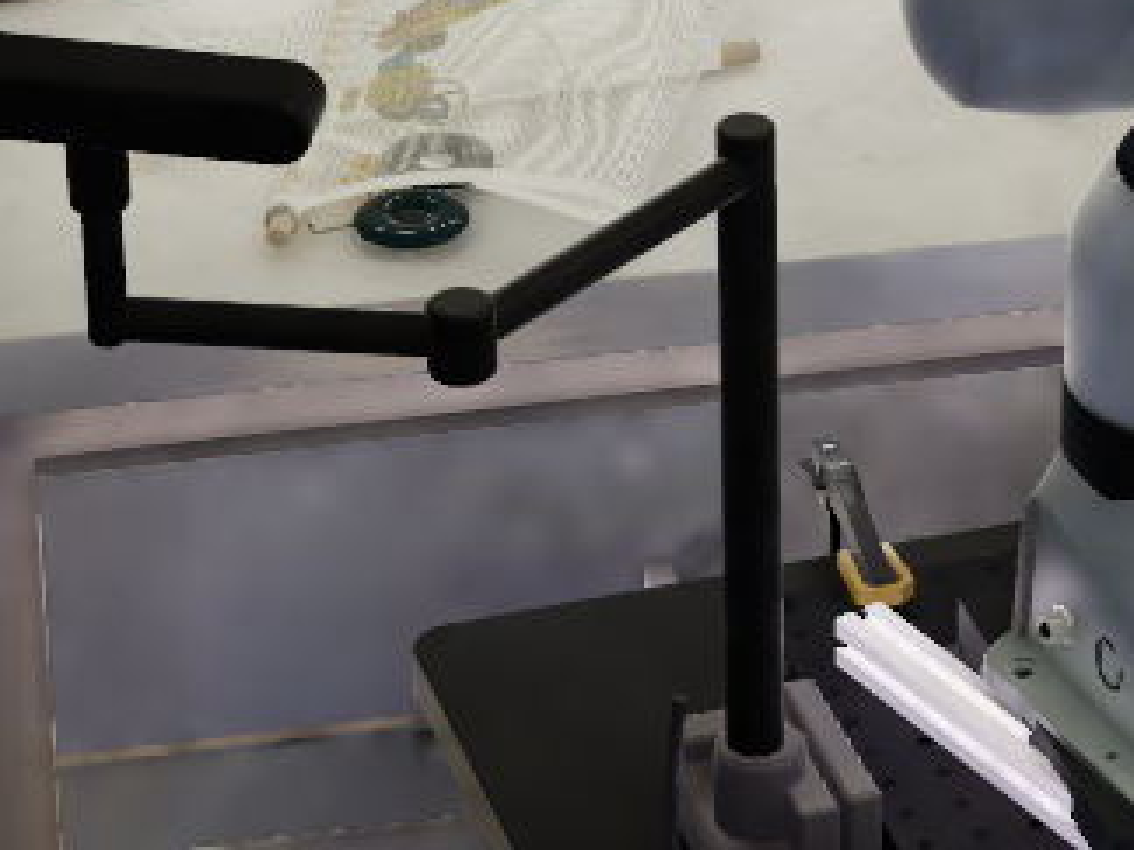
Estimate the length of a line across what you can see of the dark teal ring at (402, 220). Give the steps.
Physical size ~ 5.4 cm
Edge pixels: (354, 220), (468, 220)
Size in pixels = 468 - 354 = 114 px
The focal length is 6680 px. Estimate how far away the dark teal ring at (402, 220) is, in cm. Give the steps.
Depth = focal length * physical size / size in pixels = 6680 * 5.4 / 114 = 316.4 cm
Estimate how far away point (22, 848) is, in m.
3.256
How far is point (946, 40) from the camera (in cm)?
277.4
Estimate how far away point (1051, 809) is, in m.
2.887
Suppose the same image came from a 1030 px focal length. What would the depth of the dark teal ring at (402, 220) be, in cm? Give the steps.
Depth = focal length * physical size / size in pixels = 1030 * 5.4 / 114 = 48.8 cm
